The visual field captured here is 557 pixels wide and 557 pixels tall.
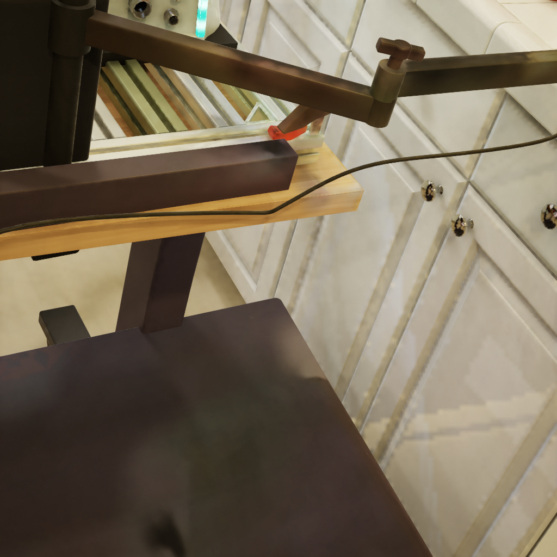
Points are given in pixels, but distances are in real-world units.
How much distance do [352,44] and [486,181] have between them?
0.365m

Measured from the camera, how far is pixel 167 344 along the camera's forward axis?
149.6cm

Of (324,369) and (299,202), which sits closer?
(299,202)

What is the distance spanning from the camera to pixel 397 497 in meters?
1.374

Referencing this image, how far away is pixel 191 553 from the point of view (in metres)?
1.241

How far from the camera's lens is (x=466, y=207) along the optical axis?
132.4 centimetres

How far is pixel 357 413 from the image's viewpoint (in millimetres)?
1646

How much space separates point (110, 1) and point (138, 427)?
0.586 m

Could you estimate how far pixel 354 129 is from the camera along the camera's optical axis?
5.058 feet

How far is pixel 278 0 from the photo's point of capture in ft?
5.512

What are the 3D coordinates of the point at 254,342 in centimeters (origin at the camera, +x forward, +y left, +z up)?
(154.2, 3.8, -10.0)

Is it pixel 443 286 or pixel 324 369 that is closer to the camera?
pixel 443 286

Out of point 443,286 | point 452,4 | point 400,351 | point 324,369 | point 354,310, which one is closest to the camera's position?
point 452,4

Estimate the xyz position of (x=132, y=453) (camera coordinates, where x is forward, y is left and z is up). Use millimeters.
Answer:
(1333, 198, -237)

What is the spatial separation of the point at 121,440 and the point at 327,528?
30.4cm

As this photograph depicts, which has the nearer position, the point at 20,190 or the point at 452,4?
the point at 20,190

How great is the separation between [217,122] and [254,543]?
0.555 metres

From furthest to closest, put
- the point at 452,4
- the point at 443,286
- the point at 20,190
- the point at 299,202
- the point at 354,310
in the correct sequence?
the point at 354,310
the point at 443,286
the point at 452,4
the point at 299,202
the point at 20,190

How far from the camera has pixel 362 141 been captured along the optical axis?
151.9 centimetres

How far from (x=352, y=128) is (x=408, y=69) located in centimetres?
72.8

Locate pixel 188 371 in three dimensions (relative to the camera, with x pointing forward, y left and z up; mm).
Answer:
(1465, 134, -139)

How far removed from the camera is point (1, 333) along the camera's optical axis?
1898mm

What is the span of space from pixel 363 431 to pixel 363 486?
264 millimetres
